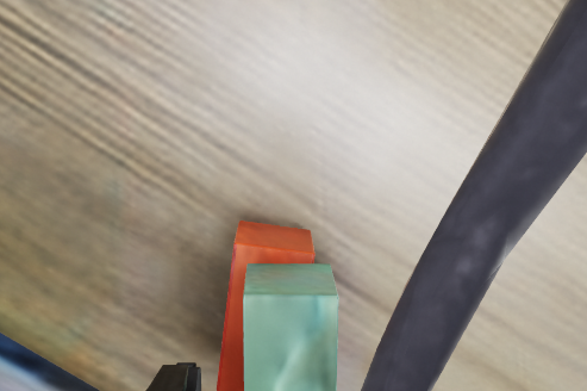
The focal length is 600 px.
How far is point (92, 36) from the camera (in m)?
0.227
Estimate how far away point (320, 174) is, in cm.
23.9
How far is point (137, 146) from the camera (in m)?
0.236
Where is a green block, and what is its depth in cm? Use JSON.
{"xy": [306, 357], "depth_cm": 19.2}
